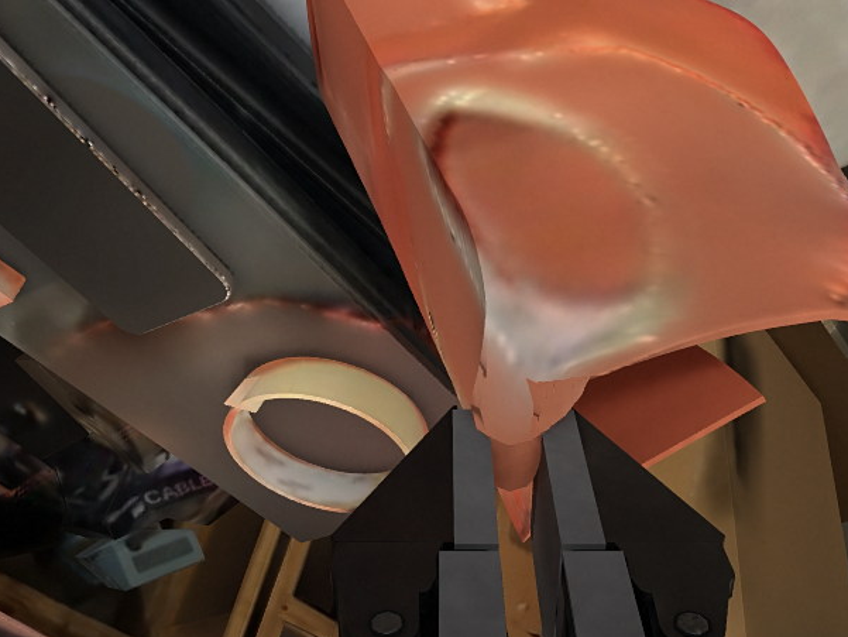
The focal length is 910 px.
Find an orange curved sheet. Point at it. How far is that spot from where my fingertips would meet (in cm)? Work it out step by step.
Where the fingertips would meet: pixel (510, 480), depth ≈ 15.8 cm
Orange curved sheet: pixel (669, 141), depth ≈ 20.5 cm
Forward = object depth - fingertip depth = 20.5 - 15.8 = 4.7 cm
Right of the fingertips ≈ 3.9 cm
Down from the fingertips ≈ -7.3 cm
Straight-line distance = √(forward² + right² + down²) = √(4.7² + 3.9² + (-7.3)²) = 9.5 cm
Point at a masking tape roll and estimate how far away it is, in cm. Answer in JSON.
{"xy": [315, 380], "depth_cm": 41.8}
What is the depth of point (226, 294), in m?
0.391
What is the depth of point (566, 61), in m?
0.226
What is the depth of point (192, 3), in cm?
36.8
